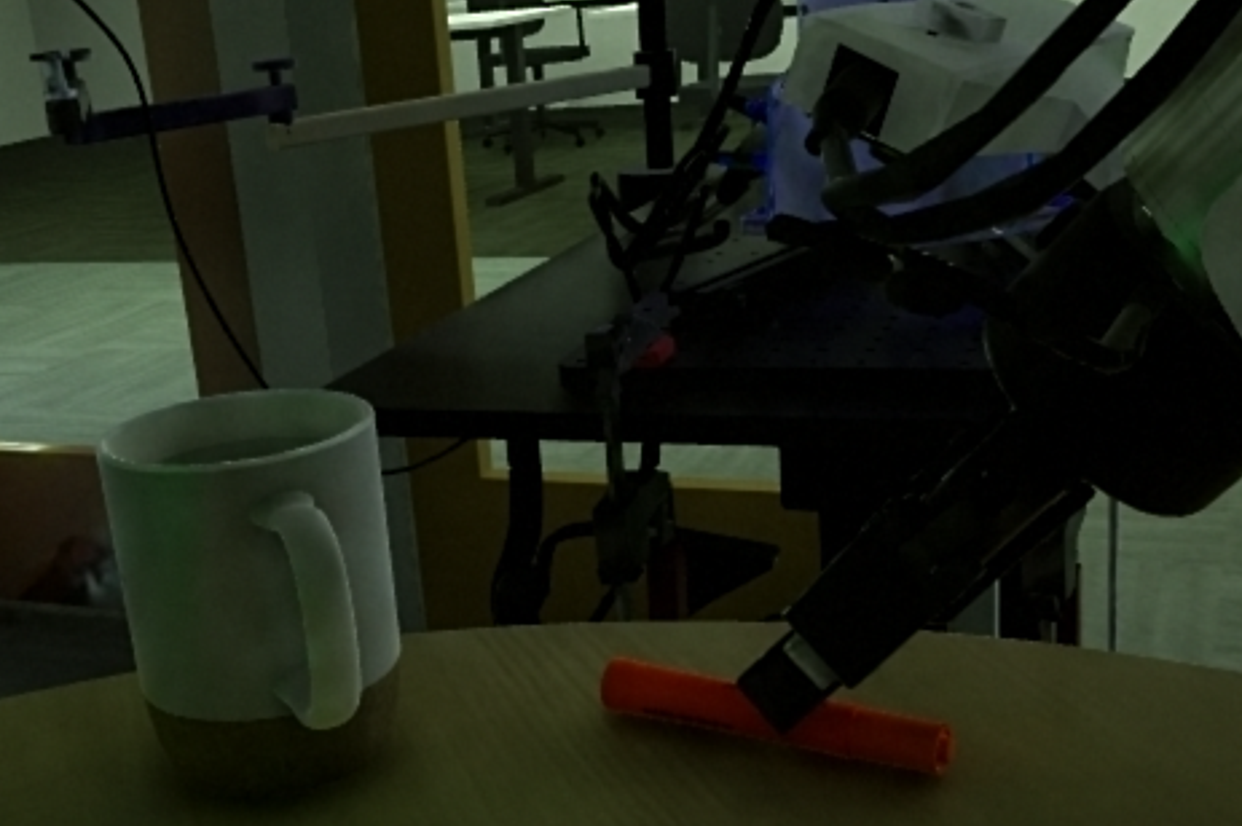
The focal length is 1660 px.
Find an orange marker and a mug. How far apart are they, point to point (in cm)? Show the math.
Orange marker: at (629, 677), depth ~ 55.2 cm
Mug: at (242, 588), depth ~ 49.7 cm
Difference in the image plane ~ 12.4 cm
Depth difference = 55.2 - 49.7 = 5.5 cm
Distance = sqrt(difference in the image plane**2 + depth difference**2) = sqrt(12.4**2 + 5.5**2) = 13.6 cm
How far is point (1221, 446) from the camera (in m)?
0.386
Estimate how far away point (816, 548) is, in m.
2.177
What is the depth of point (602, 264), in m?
1.244
